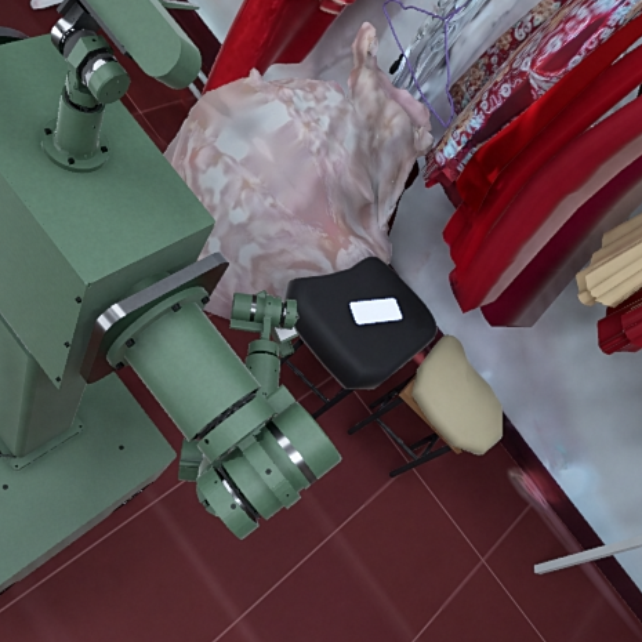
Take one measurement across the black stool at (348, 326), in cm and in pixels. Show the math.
Actual size ≈ 34.3 cm
Edge pixels: (317, 276), (382, 382)
Apparent size = √((382 − 317)² + (382 − 276)²) = 124 px
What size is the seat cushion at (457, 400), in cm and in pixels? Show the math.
Actual size ≈ 31.2 cm
Edge pixels: (427, 356), (490, 448)
Apparent size = √((490 − 427)² + (448 − 356)²) = 112 px
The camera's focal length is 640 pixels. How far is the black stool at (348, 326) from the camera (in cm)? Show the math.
Distance from the camera = focal length × actual size / apparent size = 640 × 34.3 / 124 = 177.0 cm
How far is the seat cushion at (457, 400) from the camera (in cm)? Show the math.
Distance from the camera = focal length × actual size / apparent size = 640 × 31.2 / 112 = 178.3 cm
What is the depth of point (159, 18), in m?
0.545
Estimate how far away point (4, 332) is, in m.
0.974
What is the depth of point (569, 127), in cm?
129.8
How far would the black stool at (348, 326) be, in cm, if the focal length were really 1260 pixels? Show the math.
Distance from the camera = focal length × actual size / apparent size = 1260 × 34.3 / 124 = 348.5 cm
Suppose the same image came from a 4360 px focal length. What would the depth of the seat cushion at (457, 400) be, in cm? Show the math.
Distance from the camera = focal length × actual size / apparent size = 4360 × 31.2 / 112 = 1214.6 cm
